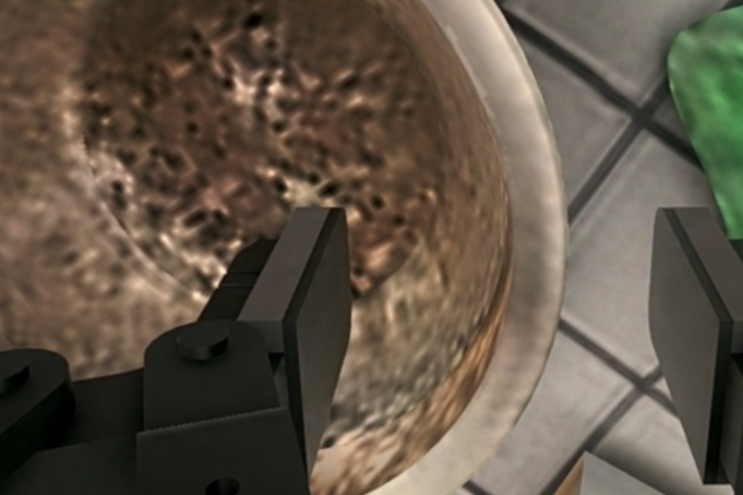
Input: Which way, and how far, should the hand shift sideways to be centered on pixel <193, 127>? Tell me briefly.
Output: About 6.2 centimeters left.
Input: Are my finger tips less than 5 centimeters off from pixel <395, 253>? (Y/N)
Output: N.
Input: Figure out whether pixel <620, 208> lies left or right of the hand. Tell me briefly.
Output: right
